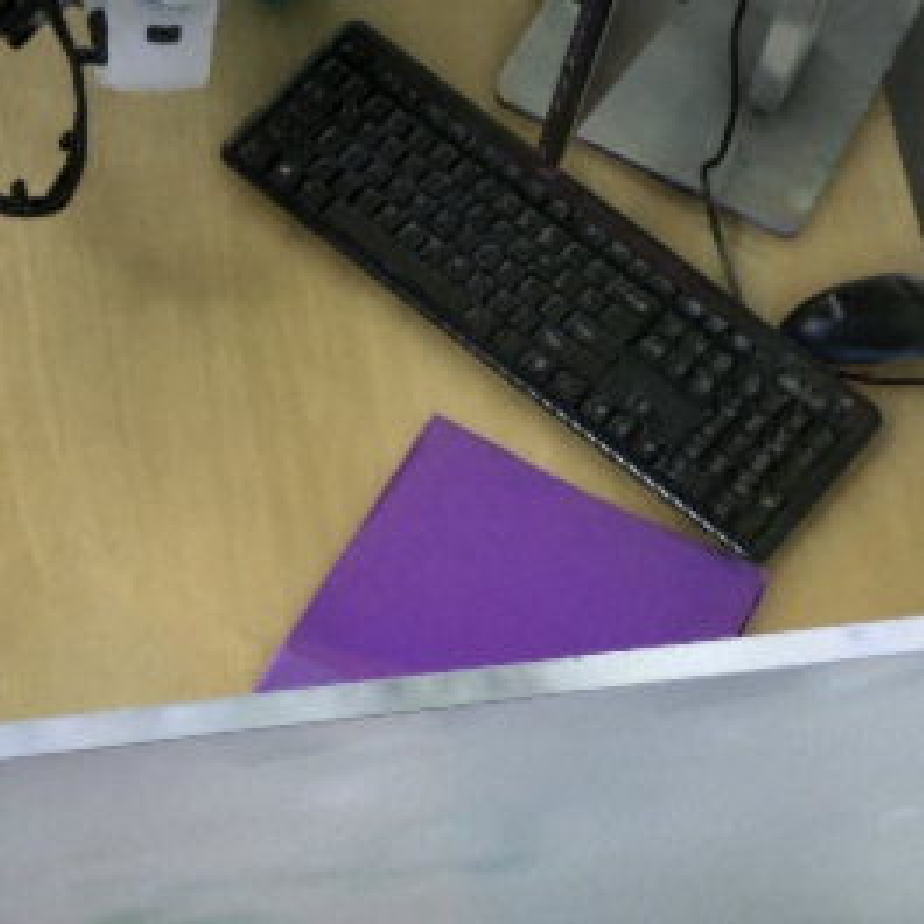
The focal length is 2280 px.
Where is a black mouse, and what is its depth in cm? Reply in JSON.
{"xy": [911, 313], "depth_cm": 147.8}
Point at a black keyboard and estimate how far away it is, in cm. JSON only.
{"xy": [733, 379], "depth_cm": 145.5}
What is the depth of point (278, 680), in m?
1.360
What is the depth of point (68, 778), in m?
0.838
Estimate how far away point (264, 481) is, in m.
1.416
